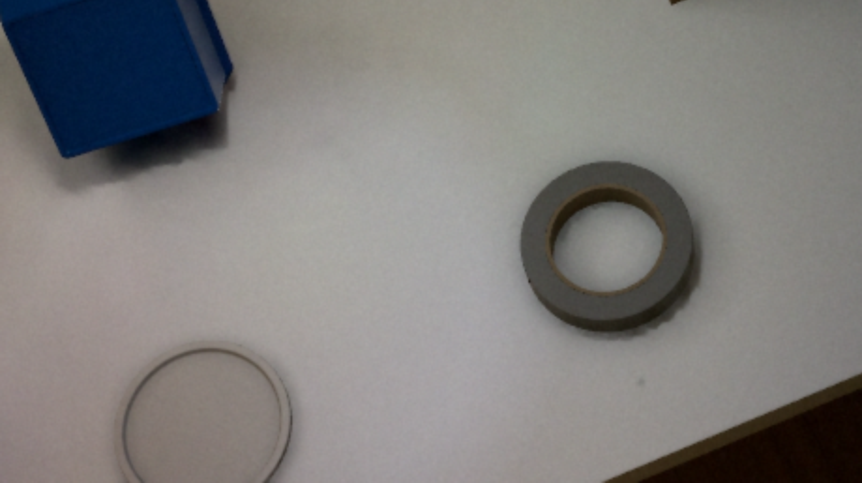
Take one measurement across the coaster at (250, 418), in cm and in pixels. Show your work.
Physical size ≈ 10.0 cm
Edge pixels: (116, 411), (291, 411)
Size in the image = 291 − 116 = 175 px
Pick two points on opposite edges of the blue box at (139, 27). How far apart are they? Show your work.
Physical size ≈ 11.6 cm
Edge pixels: (20, 65), (211, 5)
Size in the image = √((211 − 20)² + (65 − 5)²) = 200 px
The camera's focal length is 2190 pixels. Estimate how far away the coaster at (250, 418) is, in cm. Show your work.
Distance = focal length × physical size ÷ size in the image = 2190 × 10.0 ÷ 175 = 125.1 cm
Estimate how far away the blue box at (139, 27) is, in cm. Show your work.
Distance = focal length × physical size ÷ size in the image = 2190 × 11.6 ÷ 200 = 127.0 cm
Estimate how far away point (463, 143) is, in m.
1.261
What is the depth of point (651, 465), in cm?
116.9
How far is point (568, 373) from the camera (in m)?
1.192
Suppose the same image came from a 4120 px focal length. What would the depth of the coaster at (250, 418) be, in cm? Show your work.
Distance = focal length × physical size ÷ size in the image = 4120 × 10.0 ÷ 175 = 235.4 cm
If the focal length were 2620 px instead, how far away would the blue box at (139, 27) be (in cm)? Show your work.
Distance = focal length × physical size ÷ size in the image = 2620 × 11.6 ÷ 200 = 152.0 cm
